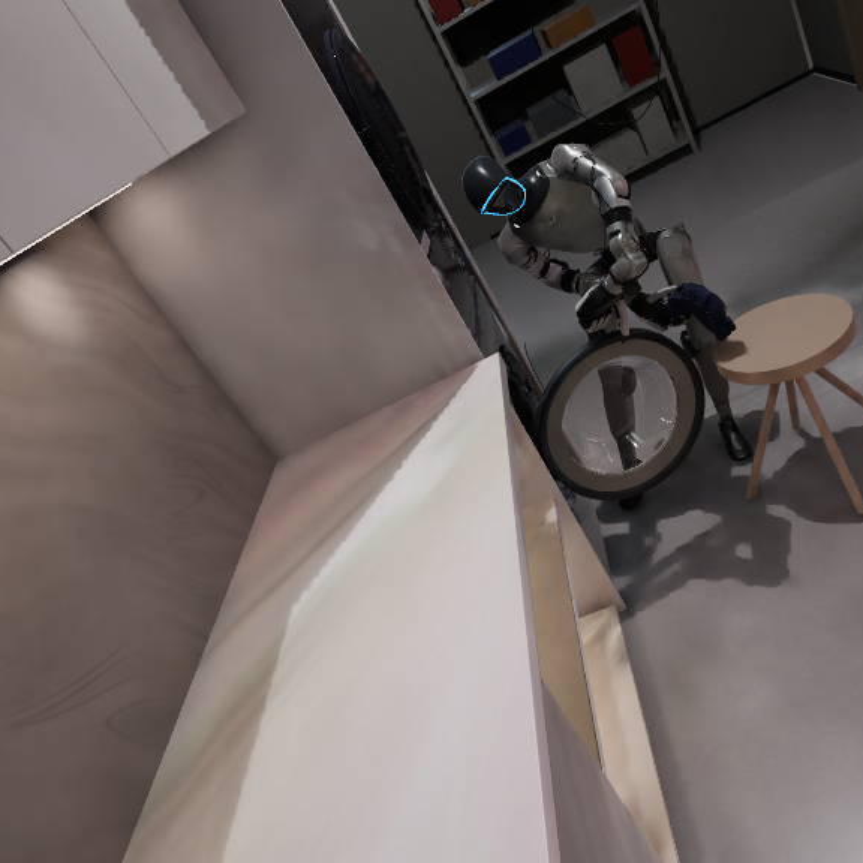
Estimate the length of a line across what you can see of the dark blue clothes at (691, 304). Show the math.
Physical span ≈ 17.7 cm
Edges: (668, 294), (733, 322)
Span in pixels = √((733 - 668)² + (322 - 294)²) = 71 px
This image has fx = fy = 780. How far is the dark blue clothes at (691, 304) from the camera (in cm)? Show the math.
Depth = focal length × physical span / span in pixels = 780 × 17.7 / 71 = 194.5 cm
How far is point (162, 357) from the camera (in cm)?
160.0
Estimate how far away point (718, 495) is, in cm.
229.8
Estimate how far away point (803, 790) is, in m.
1.515
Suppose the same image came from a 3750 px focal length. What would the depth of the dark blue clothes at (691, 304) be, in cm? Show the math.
Depth = focal length × physical span / span in pixels = 3750 × 17.7 / 71 = 934.9 cm
